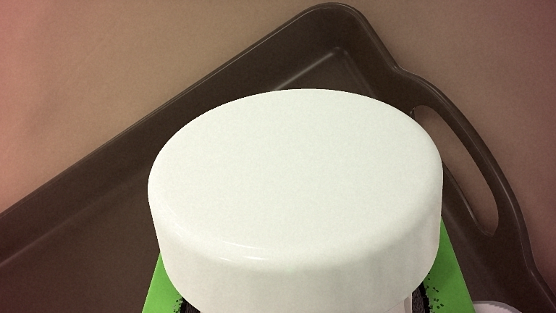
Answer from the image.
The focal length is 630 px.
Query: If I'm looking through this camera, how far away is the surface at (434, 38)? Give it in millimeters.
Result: 407 mm.
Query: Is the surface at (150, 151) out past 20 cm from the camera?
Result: Yes.
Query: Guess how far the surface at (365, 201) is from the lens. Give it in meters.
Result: 0.104 m.
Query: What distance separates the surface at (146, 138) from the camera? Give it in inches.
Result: 17.4 in.
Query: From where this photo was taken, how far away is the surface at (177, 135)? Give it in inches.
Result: 5.0 in.
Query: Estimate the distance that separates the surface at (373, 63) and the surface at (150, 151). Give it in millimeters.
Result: 168 mm.
